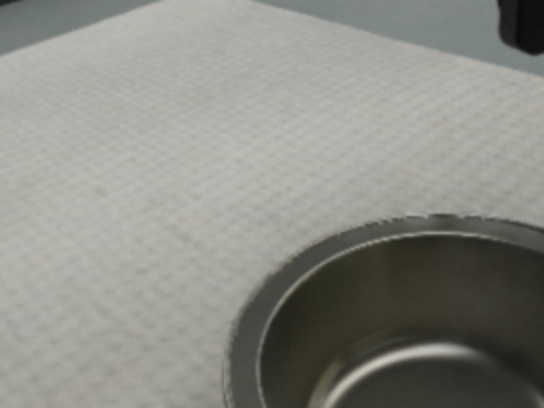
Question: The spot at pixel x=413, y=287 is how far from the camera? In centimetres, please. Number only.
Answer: 23.8

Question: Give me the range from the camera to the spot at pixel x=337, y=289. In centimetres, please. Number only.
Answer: 23.1

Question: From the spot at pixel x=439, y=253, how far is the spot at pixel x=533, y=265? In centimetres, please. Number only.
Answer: 3.2

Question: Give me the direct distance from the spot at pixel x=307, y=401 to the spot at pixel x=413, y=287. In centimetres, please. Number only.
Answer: 5.6

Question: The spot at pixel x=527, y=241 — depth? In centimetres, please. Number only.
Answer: 22.1

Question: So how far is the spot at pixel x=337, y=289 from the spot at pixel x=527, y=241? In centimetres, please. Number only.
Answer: 6.6

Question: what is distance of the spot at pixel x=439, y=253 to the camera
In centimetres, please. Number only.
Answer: 23.3

